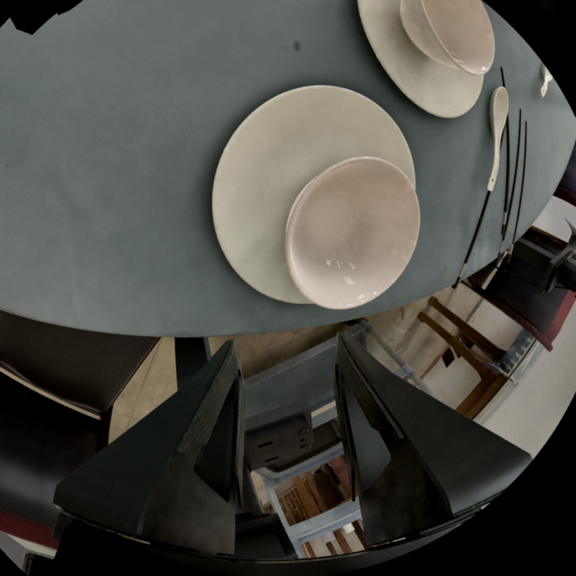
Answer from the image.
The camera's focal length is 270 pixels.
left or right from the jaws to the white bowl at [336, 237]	right
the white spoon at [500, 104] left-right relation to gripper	right
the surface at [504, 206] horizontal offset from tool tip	right by 361 mm
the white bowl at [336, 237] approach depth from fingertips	135 mm
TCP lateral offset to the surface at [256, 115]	left by 14 mm
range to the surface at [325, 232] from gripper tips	138 mm
